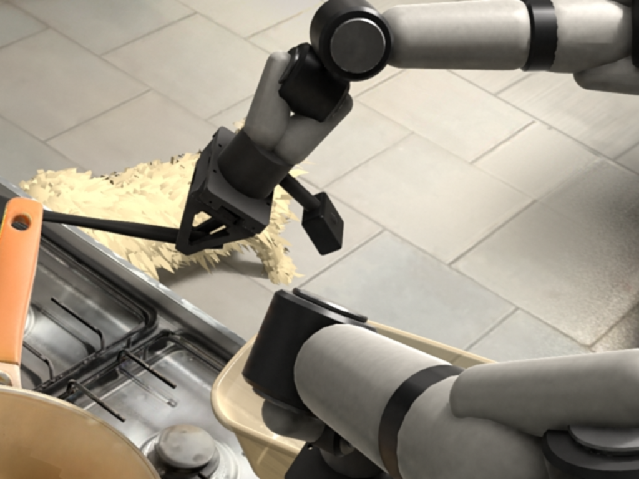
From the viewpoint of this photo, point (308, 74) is 4.2 feet away.
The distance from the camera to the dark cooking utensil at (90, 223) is 4.5 feet.
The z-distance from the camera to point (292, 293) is 2.8 feet.
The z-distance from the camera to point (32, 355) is 4.5 feet.
